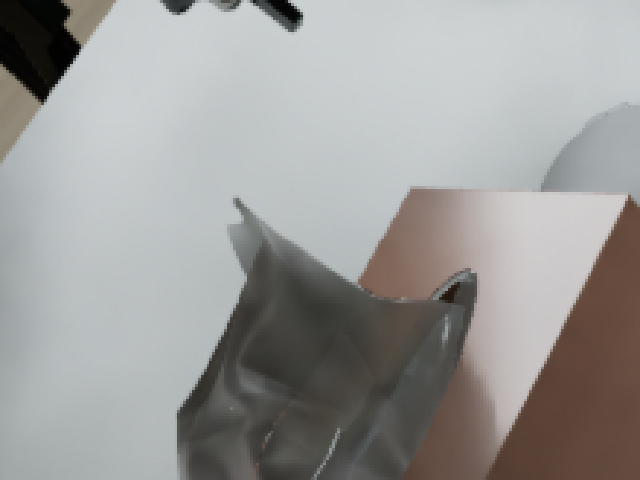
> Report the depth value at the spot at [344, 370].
approximately 64.4 cm
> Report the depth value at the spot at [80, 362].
approximately 105.0 cm
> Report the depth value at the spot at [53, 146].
approximately 124.1 cm
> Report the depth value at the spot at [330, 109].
approximately 106.1 cm
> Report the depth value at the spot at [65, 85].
approximately 129.0 cm
